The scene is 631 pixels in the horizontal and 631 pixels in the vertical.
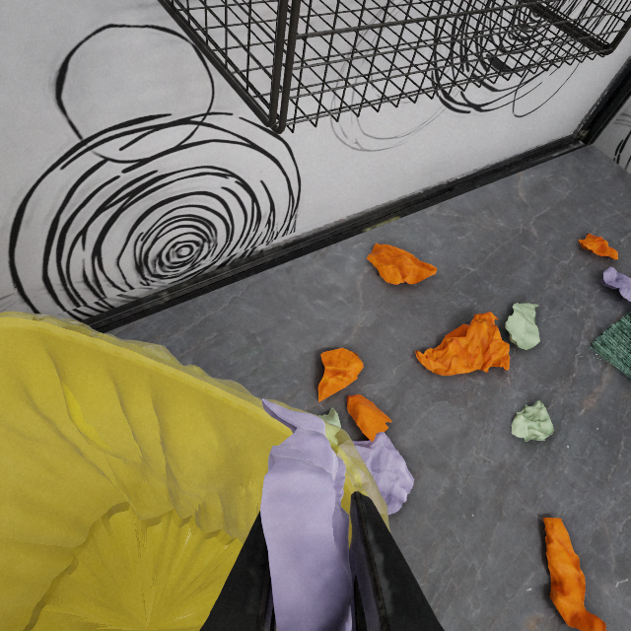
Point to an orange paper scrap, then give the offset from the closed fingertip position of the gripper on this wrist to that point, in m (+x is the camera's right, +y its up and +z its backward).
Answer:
(572,584), offset (0.225, -0.190, -0.292)

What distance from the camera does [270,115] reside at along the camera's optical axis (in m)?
0.19

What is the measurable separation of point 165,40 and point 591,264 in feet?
1.94

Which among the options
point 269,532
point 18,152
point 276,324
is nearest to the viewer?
point 269,532

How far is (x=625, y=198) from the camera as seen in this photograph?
714mm

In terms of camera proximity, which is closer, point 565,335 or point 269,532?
point 269,532

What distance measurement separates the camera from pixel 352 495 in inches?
3.77

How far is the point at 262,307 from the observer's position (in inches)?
20.13

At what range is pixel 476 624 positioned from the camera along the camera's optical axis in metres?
0.37

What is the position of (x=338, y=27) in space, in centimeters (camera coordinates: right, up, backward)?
(2.1, 25.9, -40.1)

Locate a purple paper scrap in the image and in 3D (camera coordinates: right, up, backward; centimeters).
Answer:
(306, 533), at (-0.2, -3.6, -7.4)

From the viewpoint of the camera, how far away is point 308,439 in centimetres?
10.4

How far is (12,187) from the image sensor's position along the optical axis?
35.8 cm

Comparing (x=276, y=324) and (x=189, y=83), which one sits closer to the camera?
(x=189, y=83)

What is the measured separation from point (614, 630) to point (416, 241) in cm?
44.7

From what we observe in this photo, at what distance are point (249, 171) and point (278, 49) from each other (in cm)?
32.7

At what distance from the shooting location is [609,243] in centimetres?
65.2

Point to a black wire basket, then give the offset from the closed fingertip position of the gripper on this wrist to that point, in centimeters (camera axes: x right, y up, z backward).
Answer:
(279,129), offset (-1.5, 12.4, -9.1)

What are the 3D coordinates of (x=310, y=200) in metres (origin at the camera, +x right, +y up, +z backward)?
(-0.007, 0.148, -0.576)

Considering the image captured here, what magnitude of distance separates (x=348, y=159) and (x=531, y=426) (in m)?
0.37
